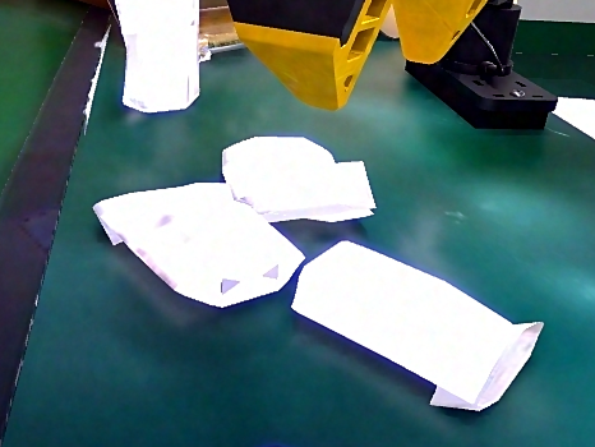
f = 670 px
Which one is deeper in the image, the white packet at x=399, y=304 or the surface at x=183, y=74?

the surface at x=183, y=74

Estimate depth: the surface at x=360, y=189.

~14.9 in

Checking: how far is the surface at x=281, y=37 from my camera right now?

~7.4 in

